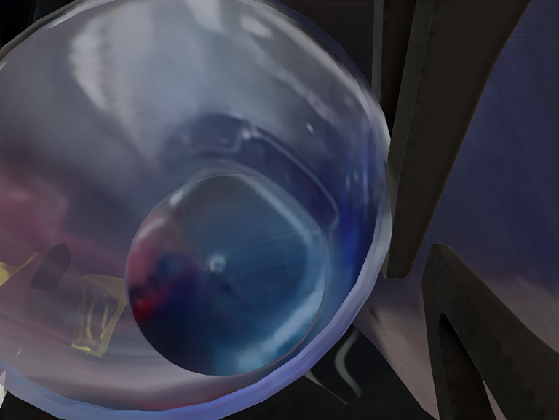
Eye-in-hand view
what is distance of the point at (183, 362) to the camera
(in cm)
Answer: 13.6 centimetres
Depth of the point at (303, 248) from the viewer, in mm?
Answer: 142 millimetres
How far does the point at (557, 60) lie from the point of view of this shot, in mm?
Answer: 212 millimetres
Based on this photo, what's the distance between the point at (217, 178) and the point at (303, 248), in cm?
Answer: 3.1 centimetres
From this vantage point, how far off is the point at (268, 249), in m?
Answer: 0.143 metres
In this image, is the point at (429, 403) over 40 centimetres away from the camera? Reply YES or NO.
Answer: NO
